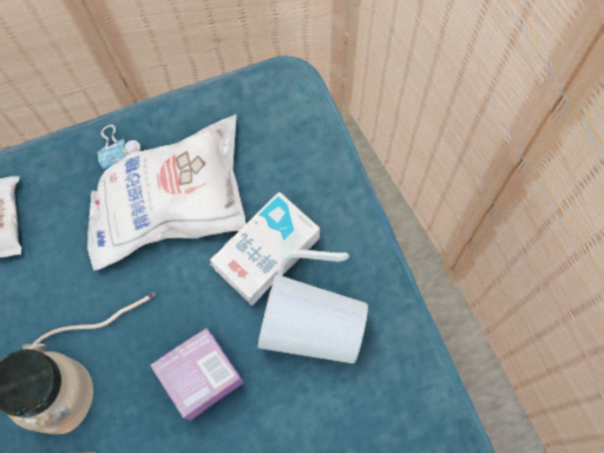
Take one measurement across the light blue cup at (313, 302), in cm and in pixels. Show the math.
True span ≈ 10.5 cm
Opposite edges: (269, 295), (367, 311)
Span in pixels = √((367 − 269)² + (311 − 295)²) = 99 px
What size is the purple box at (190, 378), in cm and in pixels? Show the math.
True span ≈ 7.0 cm
Opposite edges: (168, 393), (226, 355)
Span in pixels = √((226 − 168)² + (393 − 355)²) = 69 px
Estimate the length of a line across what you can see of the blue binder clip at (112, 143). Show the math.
True span ≈ 3.2 cm
Opposite edges: (100, 150), (123, 138)
Span in pixels = √((123 − 100)² + (150 − 138)²) = 26 px
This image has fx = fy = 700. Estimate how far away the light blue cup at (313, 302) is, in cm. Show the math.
Distance from the camera = focal length × true span ÷ span in pixels = 700 × 10.5 ÷ 99 = 74.2 cm
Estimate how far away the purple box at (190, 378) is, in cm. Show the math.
Distance from the camera = focal length × true span ÷ span in pixels = 700 × 7.0 ÷ 69 = 71.0 cm
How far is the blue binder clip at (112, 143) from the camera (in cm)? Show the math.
Distance from the camera = focal length × true span ÷ span in pixels = 700 × 3.2 ÷ 26 = 86.2 cm
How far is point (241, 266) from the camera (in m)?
0.77
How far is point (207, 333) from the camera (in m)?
0.74
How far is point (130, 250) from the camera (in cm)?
79.1
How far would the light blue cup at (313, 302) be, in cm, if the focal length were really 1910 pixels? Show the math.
Distance from the camera = focal length × true span ÷ span in pixels = 1910 × 10.5 ÷ 99 = 202.6 cm
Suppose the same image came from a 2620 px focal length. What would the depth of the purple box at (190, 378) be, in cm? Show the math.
Distance from the camera = focal length × true span ÷ span in pixels = 2620 × 7.0 ÷ 69 = 265.8 cm
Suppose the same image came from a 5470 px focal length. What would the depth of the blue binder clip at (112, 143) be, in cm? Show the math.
Distance from the camera = focal length × true span ÷ span in pixels = 5470 × 3.2 ÷ 26 = 673.2 cm
